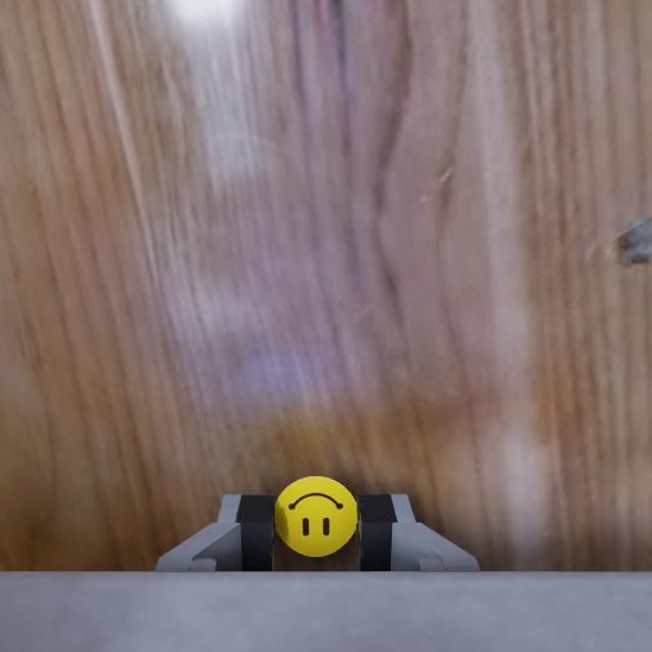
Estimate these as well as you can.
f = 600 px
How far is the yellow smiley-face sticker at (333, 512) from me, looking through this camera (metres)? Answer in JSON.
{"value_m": 0.173}
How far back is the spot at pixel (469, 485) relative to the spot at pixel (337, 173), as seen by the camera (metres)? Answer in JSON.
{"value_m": 0.028}
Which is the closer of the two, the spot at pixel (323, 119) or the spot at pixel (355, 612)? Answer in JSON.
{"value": "spot at pixel (355, 612)"}
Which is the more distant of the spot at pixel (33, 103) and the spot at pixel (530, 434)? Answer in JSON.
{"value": "spot at pixel (530, 434)"}
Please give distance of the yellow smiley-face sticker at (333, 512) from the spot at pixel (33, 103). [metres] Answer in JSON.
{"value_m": 0.150}
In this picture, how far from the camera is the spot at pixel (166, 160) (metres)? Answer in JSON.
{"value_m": 0.181}
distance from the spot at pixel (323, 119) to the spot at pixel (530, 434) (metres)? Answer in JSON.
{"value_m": 0.124}
